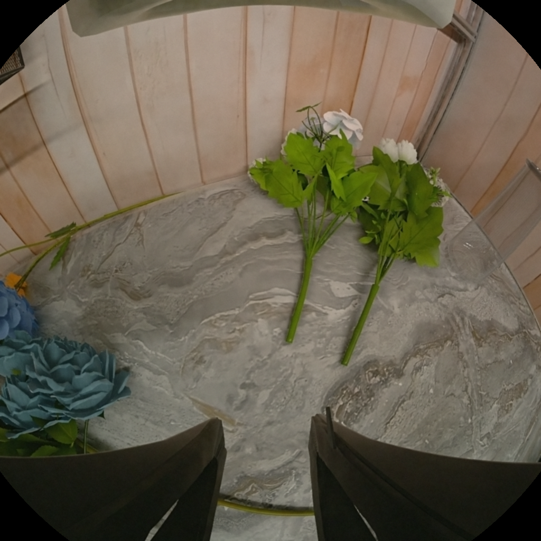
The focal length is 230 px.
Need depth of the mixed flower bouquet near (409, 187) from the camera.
about 235 mm

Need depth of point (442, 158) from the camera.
about 438 mm

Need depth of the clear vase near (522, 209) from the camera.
about 152 mm

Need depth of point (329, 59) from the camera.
about 245 mm

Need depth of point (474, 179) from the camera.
about 381 mm

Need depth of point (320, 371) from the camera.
about 204 mm

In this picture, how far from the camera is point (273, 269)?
about 257 mm

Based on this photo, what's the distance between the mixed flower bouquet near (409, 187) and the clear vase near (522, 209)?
about 160 mm

